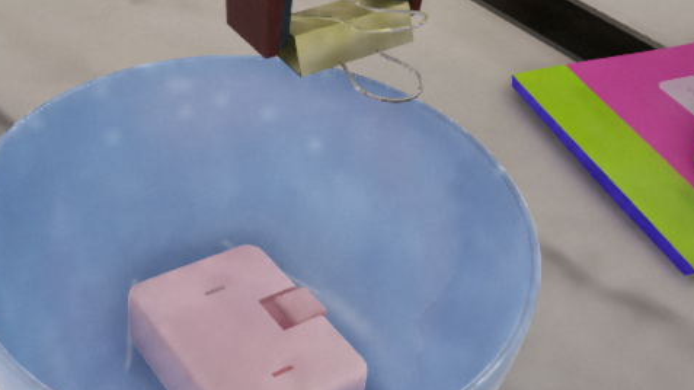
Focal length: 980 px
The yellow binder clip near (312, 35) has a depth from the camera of 0.261 metres.
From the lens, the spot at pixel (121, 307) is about 0.307 metres away.
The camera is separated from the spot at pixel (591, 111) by 0.426 metres.
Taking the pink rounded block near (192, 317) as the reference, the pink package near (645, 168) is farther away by 0.118 metres.
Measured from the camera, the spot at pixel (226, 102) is 0.312 metres away.
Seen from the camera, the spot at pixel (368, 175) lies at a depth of 0.317 metres.
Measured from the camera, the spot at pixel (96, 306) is 0.301 metres away.
